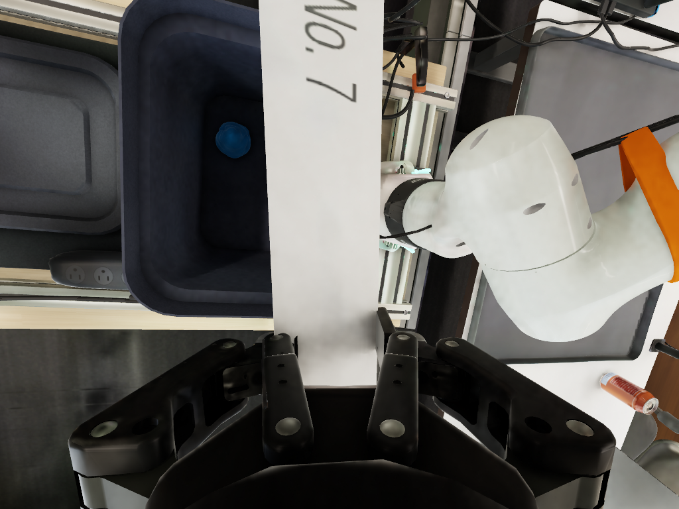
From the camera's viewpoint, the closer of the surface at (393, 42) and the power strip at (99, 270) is the power strip at (99, 270).
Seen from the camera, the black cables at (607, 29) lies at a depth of 64.8 cm.
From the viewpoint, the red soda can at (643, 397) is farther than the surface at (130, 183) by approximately 49.2 cm.
